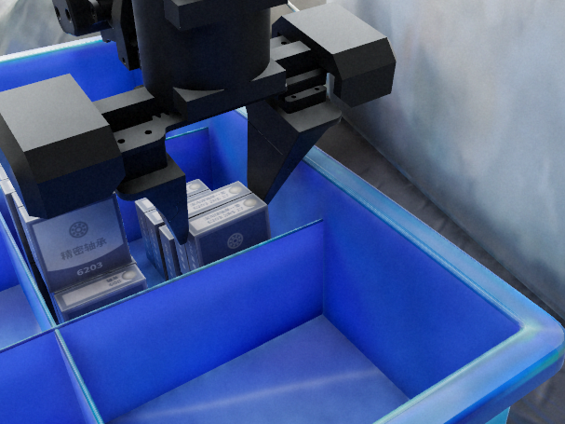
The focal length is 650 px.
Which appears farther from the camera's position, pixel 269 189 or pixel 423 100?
pixel 423 100

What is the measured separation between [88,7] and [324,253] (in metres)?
0.17

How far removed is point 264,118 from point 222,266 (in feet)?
0.26

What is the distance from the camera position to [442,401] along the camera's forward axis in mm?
216

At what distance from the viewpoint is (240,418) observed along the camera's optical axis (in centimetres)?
32.7

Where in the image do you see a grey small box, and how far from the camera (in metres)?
(214, 196), 0.366 metres

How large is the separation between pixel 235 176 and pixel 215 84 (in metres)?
0.17

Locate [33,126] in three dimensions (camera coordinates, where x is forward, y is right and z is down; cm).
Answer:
(25.7, -9.6, -3.3)

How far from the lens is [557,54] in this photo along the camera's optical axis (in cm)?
30.6

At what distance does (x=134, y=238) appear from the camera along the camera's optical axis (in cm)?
45.6

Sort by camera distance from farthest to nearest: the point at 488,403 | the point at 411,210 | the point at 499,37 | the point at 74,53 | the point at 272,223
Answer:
1. the point at 74,53
2. the point at 411,210
3. the point at 272,223
4. the point at 499,37
5. the point at 488,403

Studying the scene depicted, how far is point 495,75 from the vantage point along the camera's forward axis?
0.35 m

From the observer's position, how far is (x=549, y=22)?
30.4cm

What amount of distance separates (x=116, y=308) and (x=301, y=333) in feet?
0.38

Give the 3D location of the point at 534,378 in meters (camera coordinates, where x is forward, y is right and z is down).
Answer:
(0.229, 0.090, 0.059)

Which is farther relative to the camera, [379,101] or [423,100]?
[379,101]

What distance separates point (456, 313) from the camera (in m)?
0.27

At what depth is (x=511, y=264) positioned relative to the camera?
1.283ft
